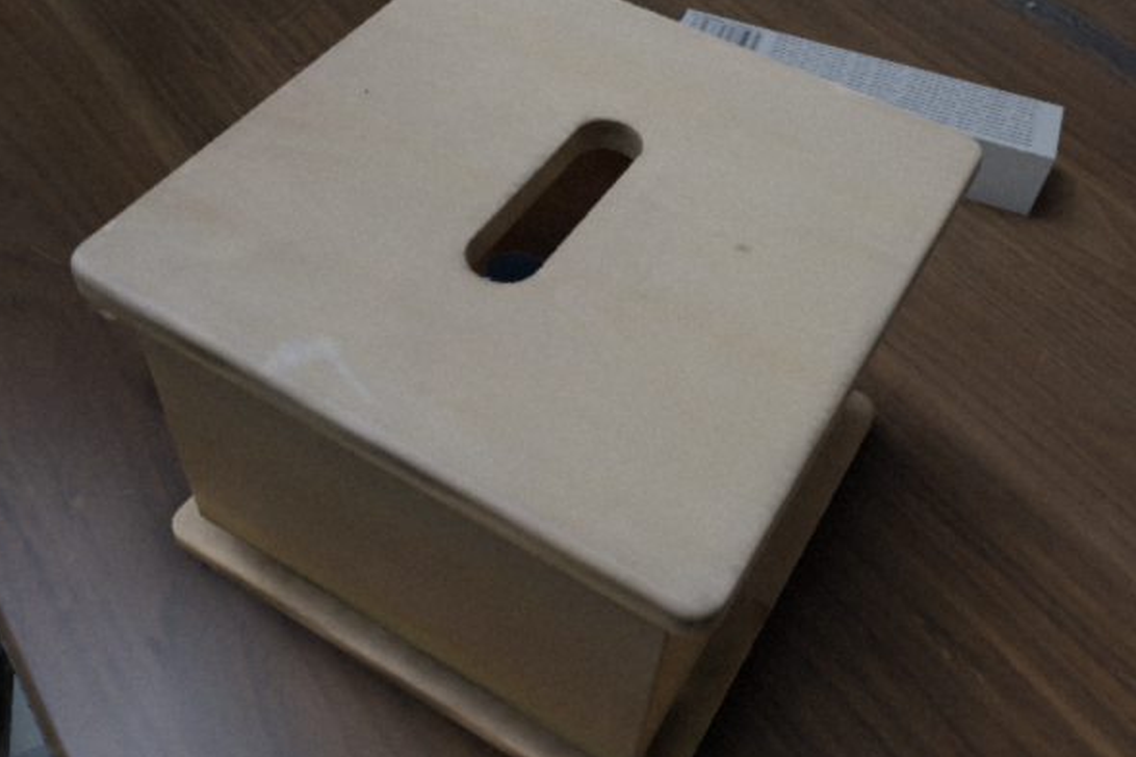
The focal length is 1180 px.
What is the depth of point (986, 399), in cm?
37.2
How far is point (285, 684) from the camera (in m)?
0.30
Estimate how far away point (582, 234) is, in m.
0.25
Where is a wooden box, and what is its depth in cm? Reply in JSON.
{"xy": [553, 472], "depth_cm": 21.3}
